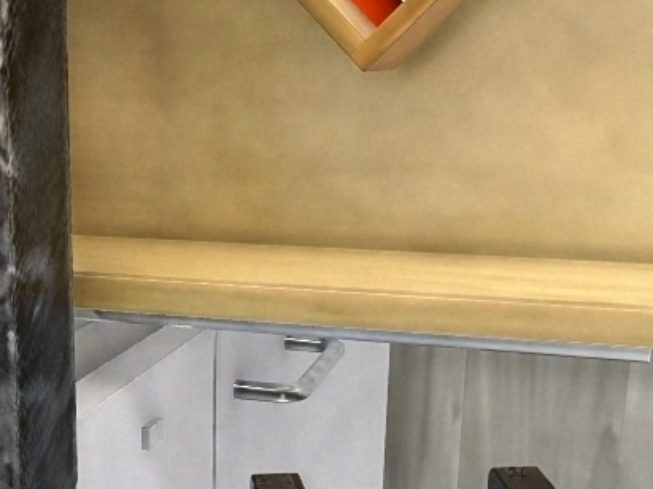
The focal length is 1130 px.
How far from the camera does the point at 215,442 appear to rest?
51.1cm

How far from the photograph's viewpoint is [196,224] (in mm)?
431

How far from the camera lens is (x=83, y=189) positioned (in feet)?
1.44

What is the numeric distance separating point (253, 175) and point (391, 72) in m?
0.06

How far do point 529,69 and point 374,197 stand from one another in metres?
0.07

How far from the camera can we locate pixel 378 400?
101.5 centimetres

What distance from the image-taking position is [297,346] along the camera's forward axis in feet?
2.07

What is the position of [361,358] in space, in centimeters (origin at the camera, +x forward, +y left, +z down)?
(90.3, -2.7, 9.0)

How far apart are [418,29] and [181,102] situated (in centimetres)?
10.3

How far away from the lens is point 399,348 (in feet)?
3.79

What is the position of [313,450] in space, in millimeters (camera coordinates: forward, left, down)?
(737, 8, 135)

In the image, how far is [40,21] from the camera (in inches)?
11.62

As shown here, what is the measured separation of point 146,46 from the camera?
425 mm

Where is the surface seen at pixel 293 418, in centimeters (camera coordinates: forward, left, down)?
(66.9, 2.0, 10.3)

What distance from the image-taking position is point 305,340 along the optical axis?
2.070ft
